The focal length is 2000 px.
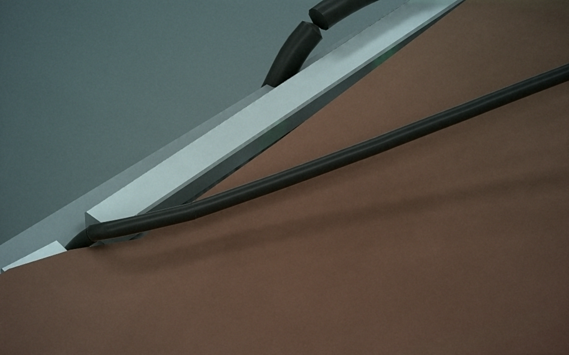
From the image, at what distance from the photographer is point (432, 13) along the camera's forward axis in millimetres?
830

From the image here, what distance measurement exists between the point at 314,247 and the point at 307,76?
101mm

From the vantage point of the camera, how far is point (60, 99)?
1954 millimetres

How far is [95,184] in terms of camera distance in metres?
1.86

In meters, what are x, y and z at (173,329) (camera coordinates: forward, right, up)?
(0.690, -0.038, -0.053)

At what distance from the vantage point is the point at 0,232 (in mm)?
1814

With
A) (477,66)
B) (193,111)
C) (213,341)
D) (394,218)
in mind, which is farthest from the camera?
(193,111)

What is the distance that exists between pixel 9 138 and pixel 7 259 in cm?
118.6

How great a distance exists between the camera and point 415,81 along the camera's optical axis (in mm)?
793

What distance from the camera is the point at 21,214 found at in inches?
72.11

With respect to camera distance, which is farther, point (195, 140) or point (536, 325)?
point (195, 140)

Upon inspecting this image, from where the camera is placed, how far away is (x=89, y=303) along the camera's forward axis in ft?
2.29

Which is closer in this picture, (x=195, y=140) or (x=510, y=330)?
(x=510, y=330)

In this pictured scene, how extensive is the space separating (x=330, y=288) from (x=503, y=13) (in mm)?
177

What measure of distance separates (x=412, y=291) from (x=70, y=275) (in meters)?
0.12

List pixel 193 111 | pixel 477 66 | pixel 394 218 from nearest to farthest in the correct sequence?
pixel 394 218, pixel 477 66, pixel 193 111

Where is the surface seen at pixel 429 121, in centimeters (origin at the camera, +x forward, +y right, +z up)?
(73.8, 5.4, 2.1)

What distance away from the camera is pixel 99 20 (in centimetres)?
204.6

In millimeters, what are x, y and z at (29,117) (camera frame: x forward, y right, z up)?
(1932, -246, 58)

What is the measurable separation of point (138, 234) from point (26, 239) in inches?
1.62

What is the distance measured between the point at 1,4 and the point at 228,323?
141.5cm

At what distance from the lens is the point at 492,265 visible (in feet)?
2.35
